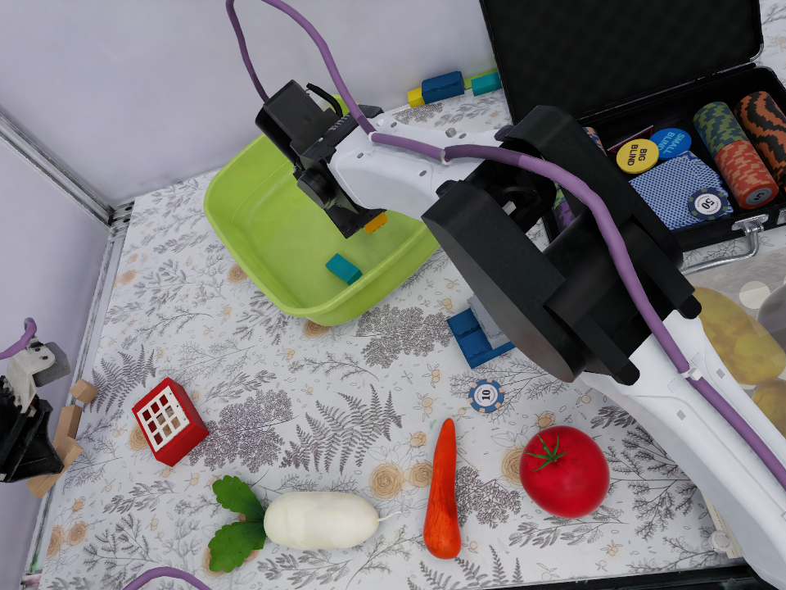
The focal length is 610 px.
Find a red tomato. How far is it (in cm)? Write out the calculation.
Pixel: (560, 452)
Edges: (534, 503), (595, 441)
Apparent size = sqrt((595 - 534)^2 + (503 - 441)^2) = 87 px
Physical size: about 7.9 cm
Distance from the camera = focal length * physical size / apparent size = 610 * 7.9 / 87 = 55.4 cm
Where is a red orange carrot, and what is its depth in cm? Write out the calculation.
Pixel: (439, 517)
Edges: (437, 441), (443, 559)
Apparent size = sqrt((443 - 437)^2 + (559 - 441)^2) = 118 px
Physical size: about 11.8 cm
Distance from the camera = focal length * physical size / apparent size = 610 * 11.8 / 118 = 61.0 cm
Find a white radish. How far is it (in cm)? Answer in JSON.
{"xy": [285, 524], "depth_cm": 62.8}
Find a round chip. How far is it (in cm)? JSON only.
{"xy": [712, 207], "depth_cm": 67.3}
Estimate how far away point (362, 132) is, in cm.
46.7
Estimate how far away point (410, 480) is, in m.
0.662
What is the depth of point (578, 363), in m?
0.321
